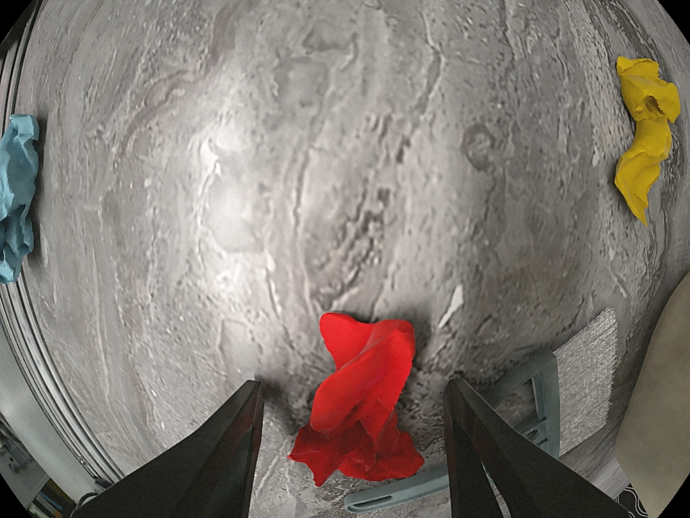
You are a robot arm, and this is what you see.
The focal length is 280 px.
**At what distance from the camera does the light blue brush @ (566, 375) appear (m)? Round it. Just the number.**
0.09

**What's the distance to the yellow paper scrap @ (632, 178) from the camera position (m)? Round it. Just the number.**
0.07

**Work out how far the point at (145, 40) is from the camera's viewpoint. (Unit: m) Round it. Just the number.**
0.06

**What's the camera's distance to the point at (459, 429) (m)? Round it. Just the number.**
0.08

